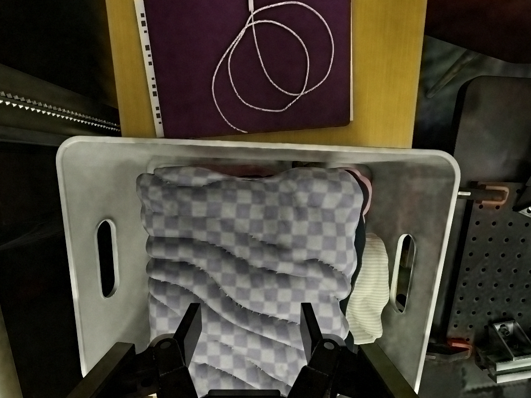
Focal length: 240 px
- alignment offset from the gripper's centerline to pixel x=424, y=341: 0.18 m right, 0.08 m down
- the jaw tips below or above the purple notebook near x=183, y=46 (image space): below
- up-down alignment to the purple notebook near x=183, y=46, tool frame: 0.28 m up
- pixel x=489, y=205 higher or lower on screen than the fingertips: higher
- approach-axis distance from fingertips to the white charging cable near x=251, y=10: 0.22 m
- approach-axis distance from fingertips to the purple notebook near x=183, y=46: 0.22 m
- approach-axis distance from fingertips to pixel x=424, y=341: 0.07 m
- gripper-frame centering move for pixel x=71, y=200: 0.19 m left, 0.07 m up
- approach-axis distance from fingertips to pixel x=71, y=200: 0.08 m
